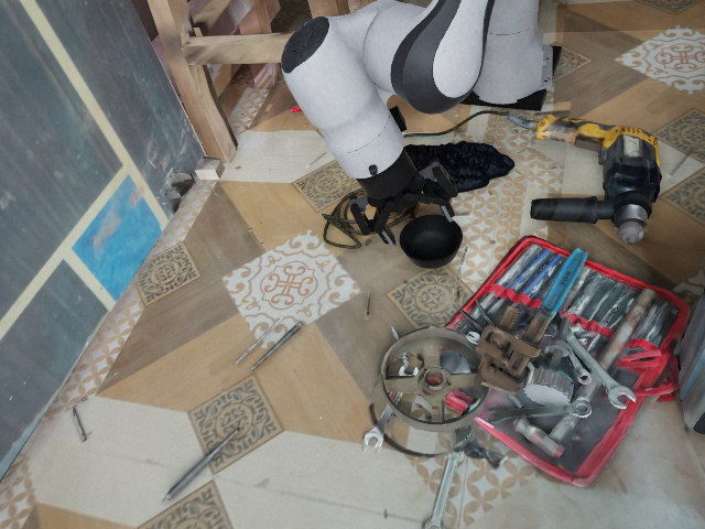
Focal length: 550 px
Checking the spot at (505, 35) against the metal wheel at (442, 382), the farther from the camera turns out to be the spot at (505, 35).
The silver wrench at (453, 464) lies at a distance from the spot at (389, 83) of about 46.8 cm.
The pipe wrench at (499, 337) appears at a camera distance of 73.1 cm.
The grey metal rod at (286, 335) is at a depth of 85.9 cm.
